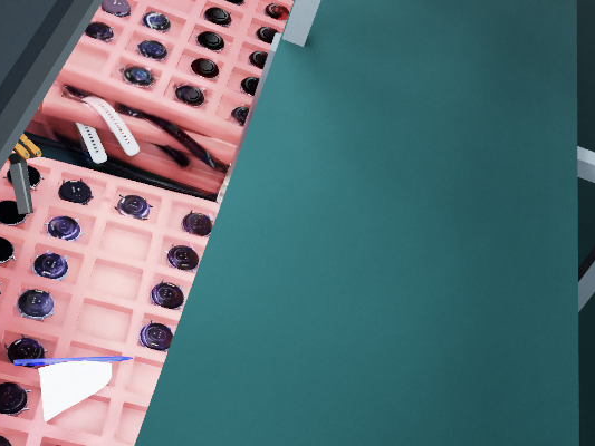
The z-distance from the camera to pixel (x=153, y=265) is 4.5 ft.
Of pixel (x=303, y=186) and pixel (x=68, y=96), the more distant from the viewpoint is pixel (x=68, y=96).
A straight line from pixel (x=246, y=112) to pixel (x=303, y=186) would be 1.4 ft long.
Comparing pixel (x=451, y=171) and pixel (x=115, y=155), the more distant object is pixel (x=115, y=155).
The distance separating pixel (x=451, y=171) and pixel (x=153, y=265) is roughly 1.4 ft.
Comparing pixel (x=246, y=112) with pixel (x=200, y=361), the object at greater depth is pixel (x=246, y=112).
As the crow flies, pixel (x=115, y=155) to pixel (x=200, y=361) is 2.1 ft.
